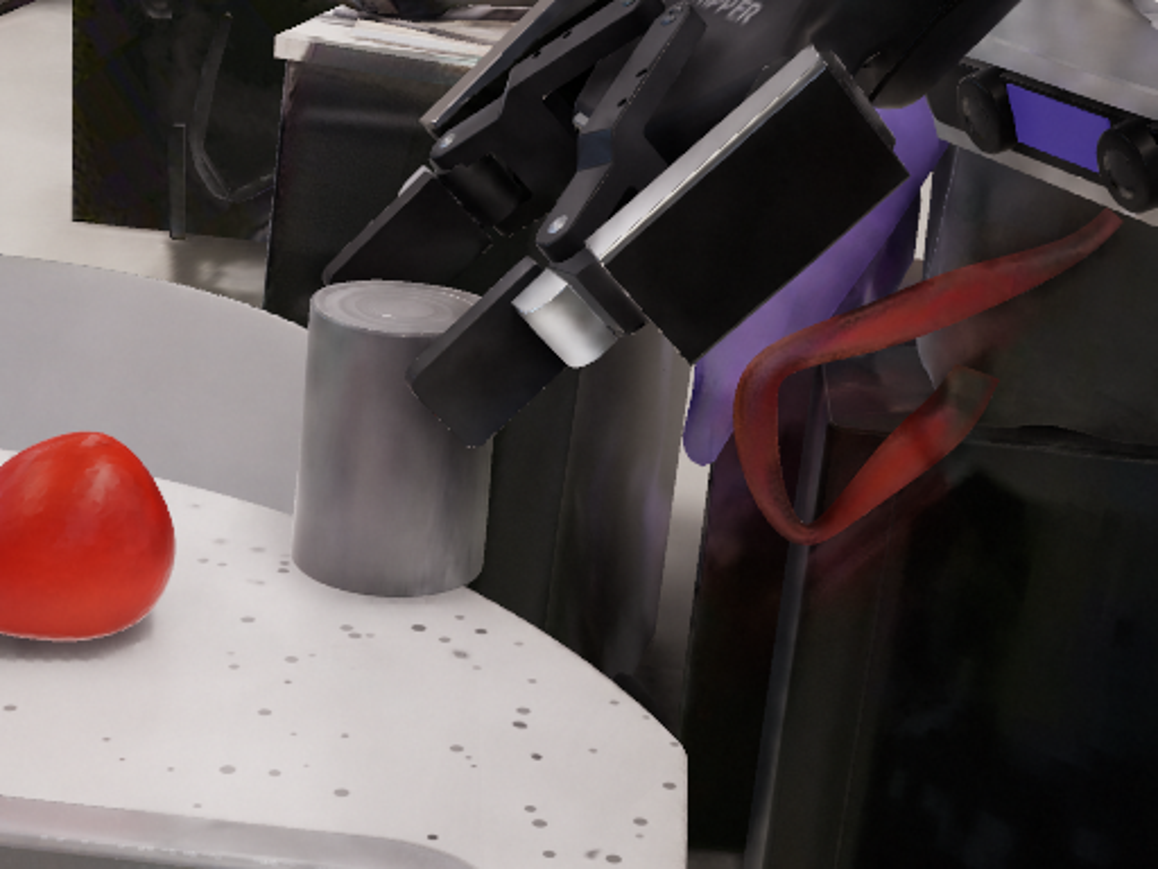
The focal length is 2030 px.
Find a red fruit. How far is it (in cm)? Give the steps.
Location: (107, 508)
Endpoints: (88, 432), (88, 640)
Span in the image = 640 − 432 = 208 px
Actual span ≈ 4.1 cm
Distance from the camera = focal length × actual span ÷ span in the image = 2030 × 4.1 ÷ 208 = 40.0 cm
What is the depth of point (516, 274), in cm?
40.9
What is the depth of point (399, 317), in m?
0.438
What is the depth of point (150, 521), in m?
0.404
